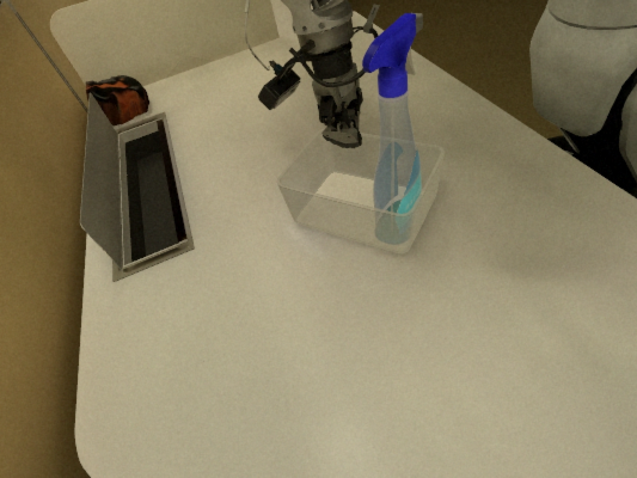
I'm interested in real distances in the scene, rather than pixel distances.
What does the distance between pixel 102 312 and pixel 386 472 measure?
45.9 cm

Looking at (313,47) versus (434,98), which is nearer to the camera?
(313,47)

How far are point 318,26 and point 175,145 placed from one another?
491 millimetres

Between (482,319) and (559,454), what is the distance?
149 mm

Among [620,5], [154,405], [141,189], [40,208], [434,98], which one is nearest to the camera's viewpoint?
[154,405]

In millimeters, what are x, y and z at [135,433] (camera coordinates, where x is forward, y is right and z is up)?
(449, -216, -229)

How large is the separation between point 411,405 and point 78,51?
1124 millimetres

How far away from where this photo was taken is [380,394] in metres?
0.424

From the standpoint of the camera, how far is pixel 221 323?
524 mm

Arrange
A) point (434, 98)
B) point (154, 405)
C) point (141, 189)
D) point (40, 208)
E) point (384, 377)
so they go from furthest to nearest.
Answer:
point (141, 189) > point (434, 98) > point (40, 208) > point (154, 405) > point (384, 377)

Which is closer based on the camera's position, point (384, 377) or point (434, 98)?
point (384, 377)

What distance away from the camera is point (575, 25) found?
573mm

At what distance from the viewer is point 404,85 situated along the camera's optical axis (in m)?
0.398

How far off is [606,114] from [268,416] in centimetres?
70.3

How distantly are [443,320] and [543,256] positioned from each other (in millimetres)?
164

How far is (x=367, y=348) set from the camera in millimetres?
462

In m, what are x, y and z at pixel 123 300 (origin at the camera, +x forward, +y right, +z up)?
(0.583, -0.298, -0.094)

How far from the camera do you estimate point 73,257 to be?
687mm

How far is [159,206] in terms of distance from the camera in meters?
0.844

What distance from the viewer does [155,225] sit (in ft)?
2.639

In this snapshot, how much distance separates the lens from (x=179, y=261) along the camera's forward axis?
614 mm

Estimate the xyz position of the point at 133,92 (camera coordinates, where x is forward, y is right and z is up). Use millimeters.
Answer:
(926, -450, 356)
